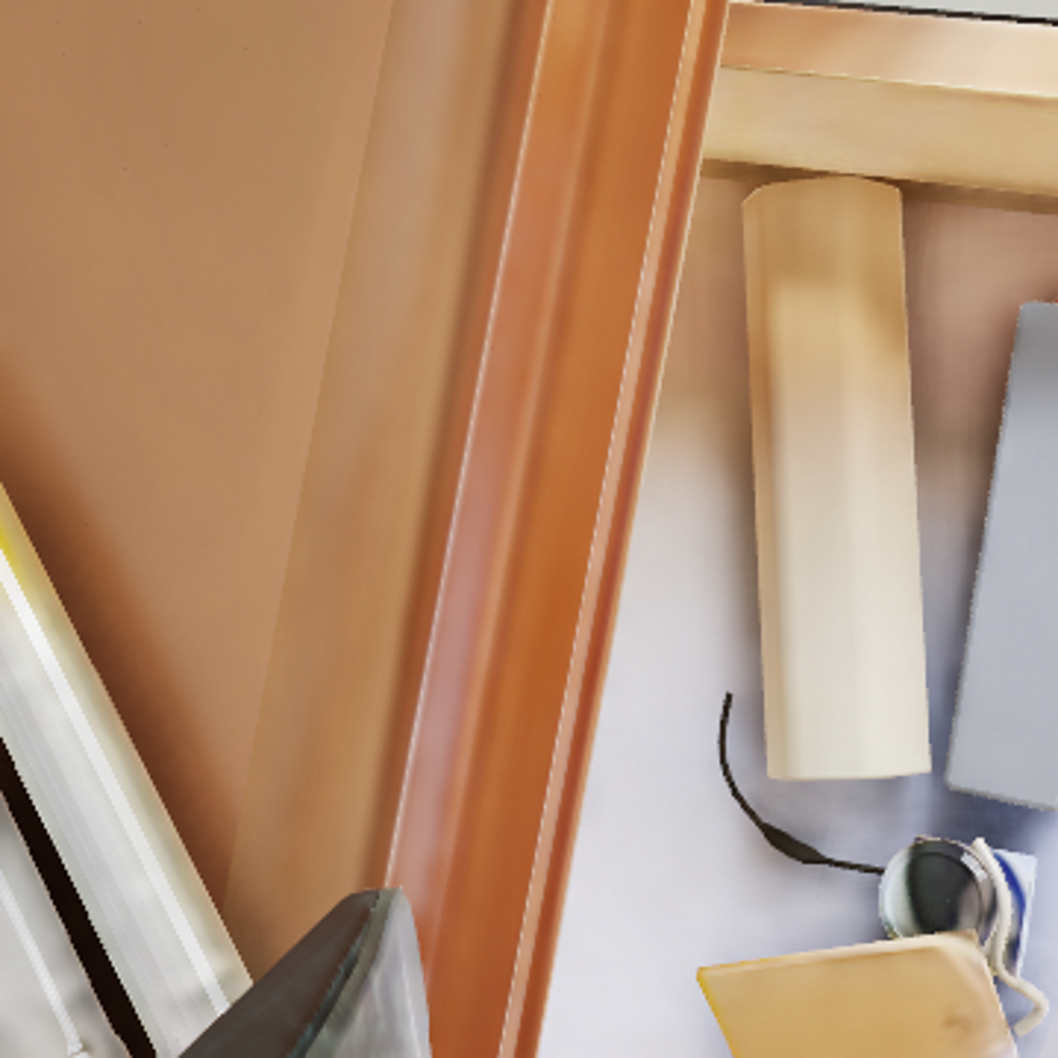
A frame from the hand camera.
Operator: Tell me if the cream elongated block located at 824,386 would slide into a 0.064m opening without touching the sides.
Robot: yes
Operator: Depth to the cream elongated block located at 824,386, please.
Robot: approximately 0.36m
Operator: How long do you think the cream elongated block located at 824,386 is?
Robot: approximately 0.13m
